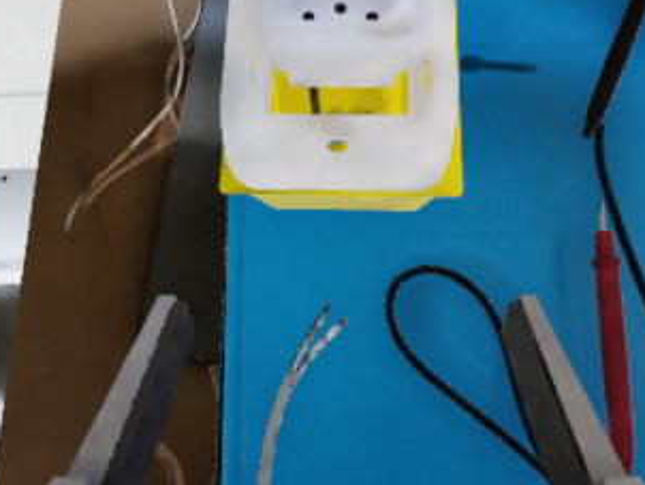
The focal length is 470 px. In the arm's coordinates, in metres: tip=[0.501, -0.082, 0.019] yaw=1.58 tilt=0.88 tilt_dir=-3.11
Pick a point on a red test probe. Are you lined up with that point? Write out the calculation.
Red test probe: pixel (607, 330)
Going straight down, the gripper lands at: (350, 319)
Gap right in the picture ~ 0.088 m
Gap up in the picture ~ -0.004 m
Picture right, in the arm's axes = (cos(yaw), sin(yaw)) = (cos(1.58), sin(1.58)) = (-0.009, 1.000)
Picture up, in the arm's axes = (-sin(yaw), cos(yaw)) = (-1.000, -0.009)
Move = gap right * picture right + gap up * picture up = 0.088 * (-0.009, 1.000) + (-0.004) * (-1.000, -0.009) = (0.003, 0.088) m
New position = tip + move = (0.501, -0.082) + (0.003, 0.088) = (0.504, 0.006) m
Distance to move = sqrt(0.003**2 + 0.088**2) = 0.088 m
Lined up (within 0.02 m)? 0.088 >= 0.02, so no
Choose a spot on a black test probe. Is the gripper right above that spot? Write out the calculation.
Black test probe: pixel (620, 48)
Going straight down, the gripper lands at: (350, 319)
Gap right in the picture ~ 0.106 m
Gap up in the picture ~ 0.103 m
Picture right, in the arm's axes = (cos(yaw), sin(yaw)) = (cos(1.58), sin(1.58)) = (-0.009, 1.000)
Picture up, in the arm's axes = (-sin(yaw), cos(yaw)) = (-1.000, -0.009)
Move = gap right * picture right + gap up * picture up = 0.106 * (-0.009, 1.000) + 0.103 * (-1.000, -0.009) = (-0.104, 0.105) m
New position = tip + move = (0.501, -0.082) + (-0.104, 0.105) = (0.397, 0.023) m
Distance to move = sqrt((-0.104)**2 + 0.105**2) = 0.148 m
Lined up (within 0.02 m)? 0.148 >= 0.02, so no
